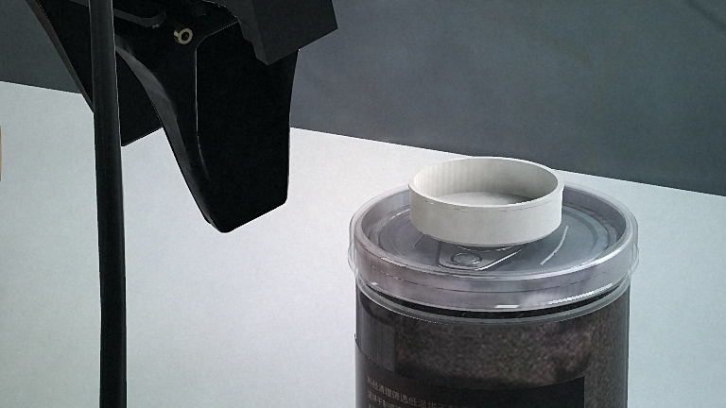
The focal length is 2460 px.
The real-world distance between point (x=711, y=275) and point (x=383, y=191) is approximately 15.3 cm.
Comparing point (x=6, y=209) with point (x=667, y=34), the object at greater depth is point (x=667, y=34).
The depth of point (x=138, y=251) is 94.5 cm.
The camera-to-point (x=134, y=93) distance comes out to 66.6 cm.
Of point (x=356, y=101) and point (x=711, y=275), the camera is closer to point (x=711, y=275).
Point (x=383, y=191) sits 100.5 cm from the camera.
